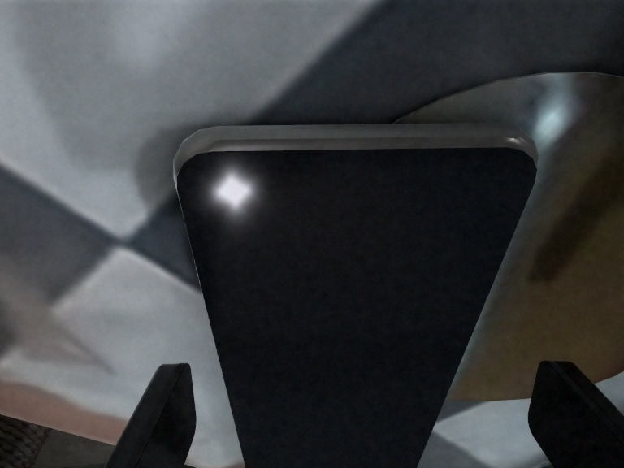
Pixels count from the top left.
<question>What distance separates the surface at column 62, row 153 from the camera? I need it in cm. Number only.</question>
<answer>8.8</answer>
<question>Estimate the distance from the camera to the black phone located at column 338, row 276. I need it in cm. Number only.</question>
<answer>9.6</answer>
<question>Depth to the surface at column 378, row 15, please. I need it in cm. Number only.</question>
<answer>7.3</answer>
<question>In this image, is the surface at column 406, row 37 over 3 cm away from the camera? Reply YES or NO.</question>
<answer>YES</answer>
<question>distance camera the surface at column 593, row 150
I need it in cm. Number only.</question>
<answer>9.0</answer>
<question>Guess how far the surface at column 60, row 202 is from the lens. I need it in cm. Number only.</question>
<answer>9.6</answer>
<question>How far back from the lens is the surface at column 382, row 93? I need it in cm. Number only.</question>
<answer>8.3</answer>
<question>what depth is the surface at column 236, row 86 at
I need it in cm. Number only.</question>
<answer>8.0</answer>
